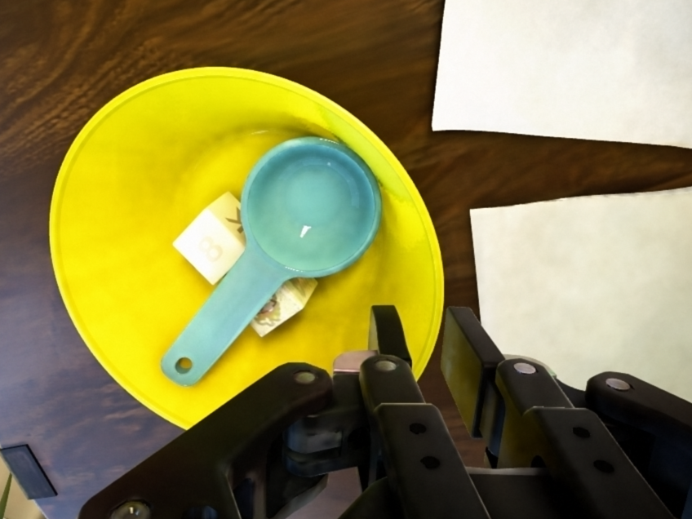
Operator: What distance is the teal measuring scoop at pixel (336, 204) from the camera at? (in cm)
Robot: 27.5 centimetres
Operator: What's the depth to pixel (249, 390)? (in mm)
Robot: 113 millimetres
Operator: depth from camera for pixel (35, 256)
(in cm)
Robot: 33.6 centimetres
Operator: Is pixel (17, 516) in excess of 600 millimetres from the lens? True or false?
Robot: True
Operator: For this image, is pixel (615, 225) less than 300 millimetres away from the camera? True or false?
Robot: True
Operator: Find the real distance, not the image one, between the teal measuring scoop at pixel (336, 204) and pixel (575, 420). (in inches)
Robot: 7.4 inches
